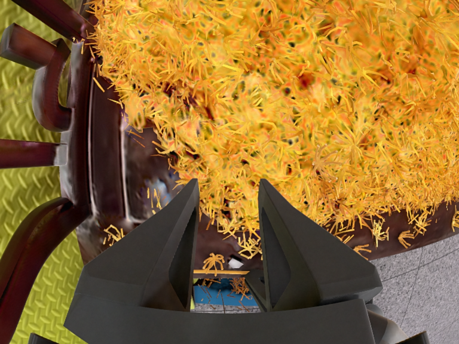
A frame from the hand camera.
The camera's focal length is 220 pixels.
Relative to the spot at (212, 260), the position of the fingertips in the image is higher.
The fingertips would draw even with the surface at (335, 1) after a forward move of 2.9 in.
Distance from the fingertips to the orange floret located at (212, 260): 5.3 in.
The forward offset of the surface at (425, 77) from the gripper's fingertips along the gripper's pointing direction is 1.5 in.
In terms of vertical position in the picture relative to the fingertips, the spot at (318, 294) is further down.
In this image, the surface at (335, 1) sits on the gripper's right.
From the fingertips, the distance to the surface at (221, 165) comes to 2.7 in.
